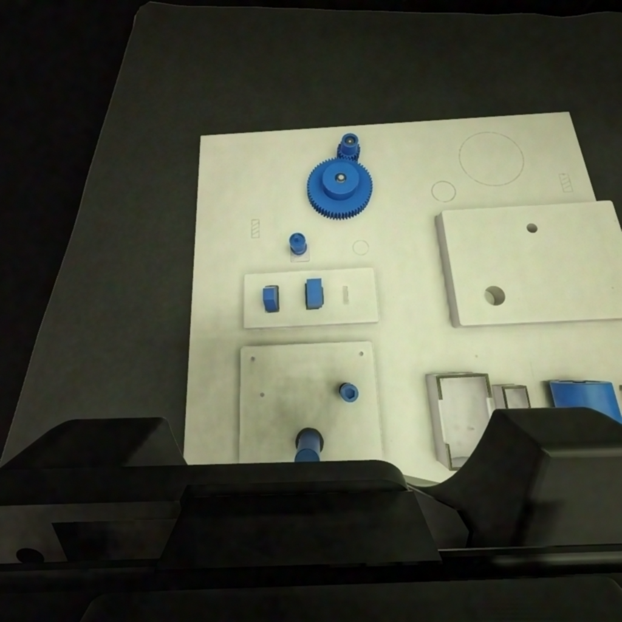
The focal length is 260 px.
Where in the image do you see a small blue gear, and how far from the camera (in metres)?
(350, 149), 0.244 metres

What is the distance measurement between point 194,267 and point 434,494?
9.54 inches

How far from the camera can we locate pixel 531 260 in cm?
21.9

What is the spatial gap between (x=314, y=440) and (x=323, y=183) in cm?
21.5

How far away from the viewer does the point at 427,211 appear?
0.810 feet

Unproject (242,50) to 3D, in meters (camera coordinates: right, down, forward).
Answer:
(-0.081, -0.308, 0.304)

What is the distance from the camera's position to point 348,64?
29.5cm

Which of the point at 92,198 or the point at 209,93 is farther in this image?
the point at 209,93

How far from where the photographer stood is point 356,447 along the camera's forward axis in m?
0.198

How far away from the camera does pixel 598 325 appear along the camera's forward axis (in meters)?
0.220

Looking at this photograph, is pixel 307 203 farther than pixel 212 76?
No

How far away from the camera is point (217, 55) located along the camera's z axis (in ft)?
0.998

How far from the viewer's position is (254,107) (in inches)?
11.29

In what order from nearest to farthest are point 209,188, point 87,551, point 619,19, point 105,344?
point 87,551, point 105,344, point 209,188, point 619,19

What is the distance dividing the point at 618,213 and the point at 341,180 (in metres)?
0.269

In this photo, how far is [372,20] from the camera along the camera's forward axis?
304mm

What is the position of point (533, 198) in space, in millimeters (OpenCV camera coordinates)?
(212, -108, 246)

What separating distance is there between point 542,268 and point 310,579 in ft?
0.921
